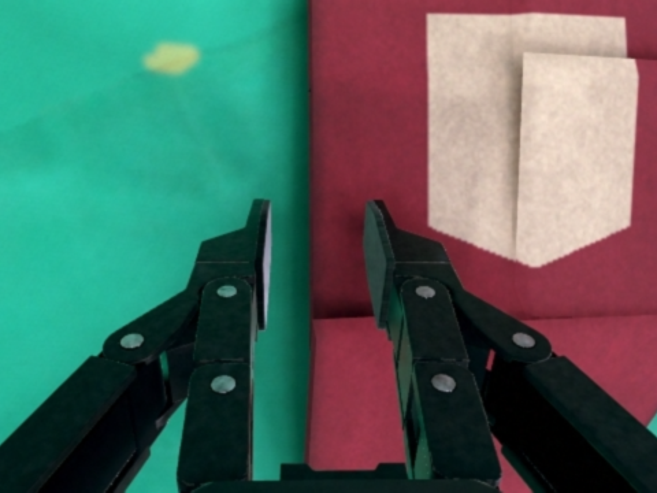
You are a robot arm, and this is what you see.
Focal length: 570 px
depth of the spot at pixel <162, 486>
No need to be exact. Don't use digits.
Nineteen centimetres.
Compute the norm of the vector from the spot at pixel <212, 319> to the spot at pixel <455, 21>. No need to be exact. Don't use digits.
Thirteen centimetres.
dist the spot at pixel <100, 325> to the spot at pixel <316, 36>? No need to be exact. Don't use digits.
Eleven centimetres.
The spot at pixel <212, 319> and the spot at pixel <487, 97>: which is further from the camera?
The spot at pixel <487, 97>.
